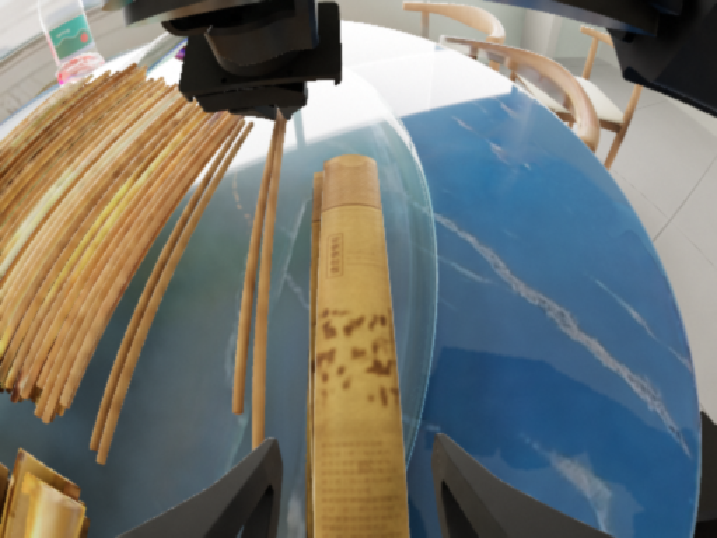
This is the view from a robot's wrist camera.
The distance between the lens and the dining chair near x=556, y=74 is 55.1 centimetres.
From the look of it, the long yellow-brown packet near x=345, y=461 is 10.9 centimetres from the camera.
Going straight from the dining chair near x=556, y=74 to point x=364, y=166 covers 61.7 centimetres.
